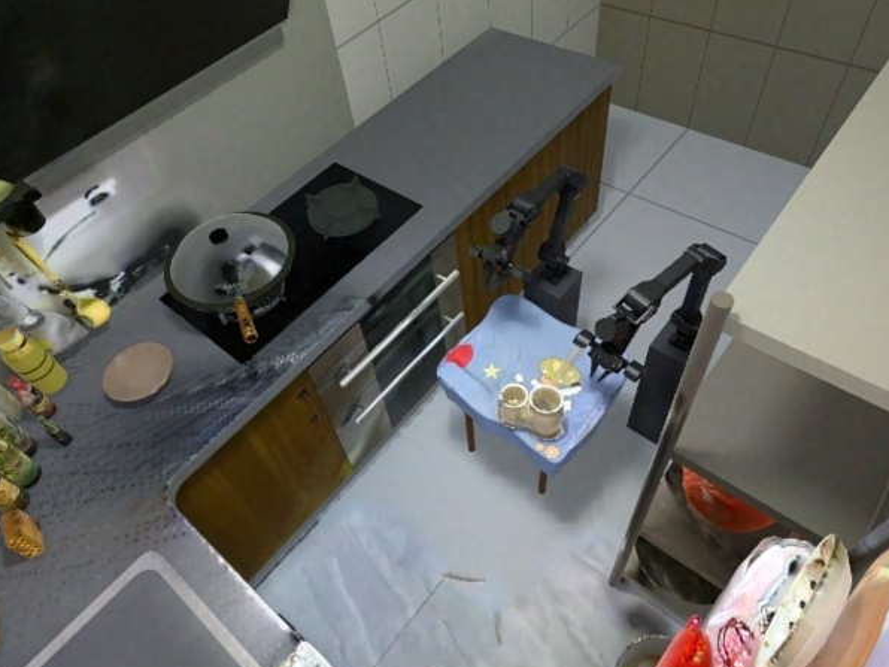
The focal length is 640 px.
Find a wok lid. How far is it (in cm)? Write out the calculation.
Location: (230, 251)
Opposite edges: (174, 284), (283, 230)
Apparent size = √((283 - 174)² + (284 - 230)²) = 122 px
Actual size ≈ 31.8 cm
Distance from the camera = focal length · actual size / apparent size = 640 · 31.8 / 122 = 166.8 cm
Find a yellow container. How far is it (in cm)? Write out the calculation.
Location: (51, 381)
Opposite edges: (0, 331), (58, 389)
Apparent size = √((58 - 0)² + (389 - 331)²) = 82 px
Actual size ≈ 21.2 cm
Distance from the camera = focal length · actual size / apparent size = 640 · 21.2 / 82 = 165.5 cm
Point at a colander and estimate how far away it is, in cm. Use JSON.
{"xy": [821, 596], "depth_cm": 73.3}
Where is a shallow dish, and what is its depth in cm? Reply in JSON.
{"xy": [137, 378], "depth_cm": 169.9}
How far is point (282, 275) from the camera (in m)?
1.678
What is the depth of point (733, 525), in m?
1.579
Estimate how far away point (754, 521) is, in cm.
157.4
